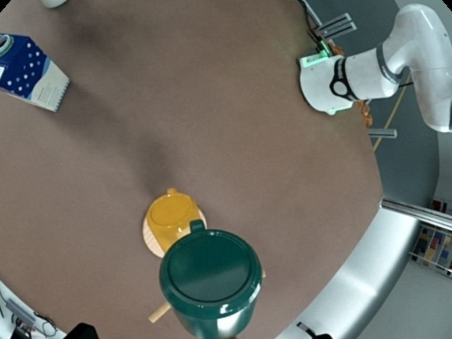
Does point column 74, row 247 lie left or right of the jaws?
left

Is point column 234, row 169 higher or lower than the gripper's aim point in the wrist camera, and by what distance (centimetres)? No need to be exact.
10 up

Say whether the arm needs to shift left or right to align with point column 71, row 241.
left

What left-right shift would put the TCP in line with point column 234, row 169 (centimetres)? No need to be exact.
3 right

Along the direction of approach, how far does the green mug seen at column 211, row 282 lie ahead of the tips (centimetres)? No need to be exact. Digits only.
4

